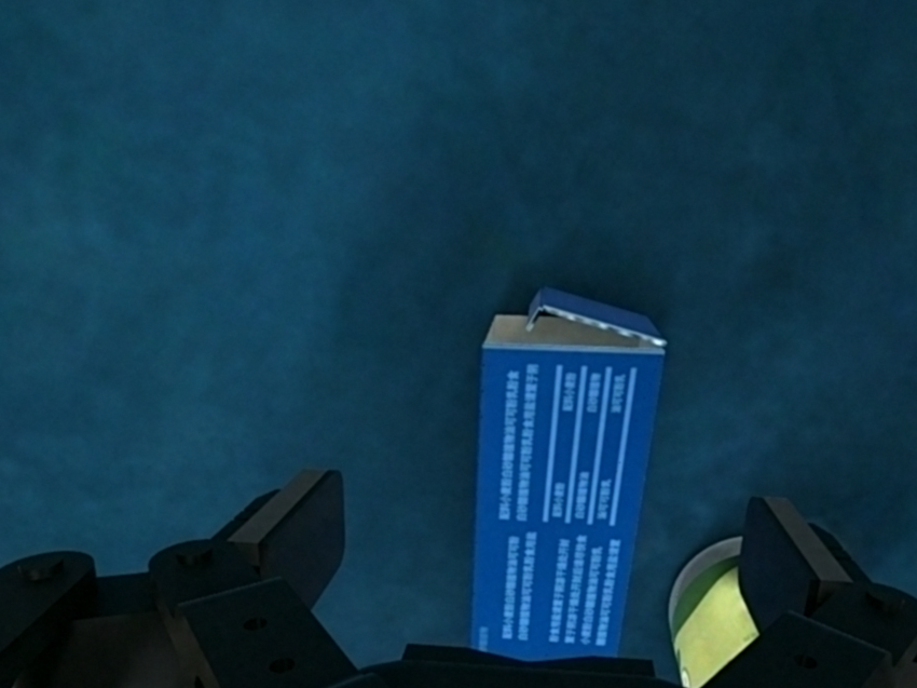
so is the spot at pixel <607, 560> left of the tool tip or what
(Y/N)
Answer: N
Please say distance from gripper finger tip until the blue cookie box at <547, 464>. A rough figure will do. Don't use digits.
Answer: five centimetres
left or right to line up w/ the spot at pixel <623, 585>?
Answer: right
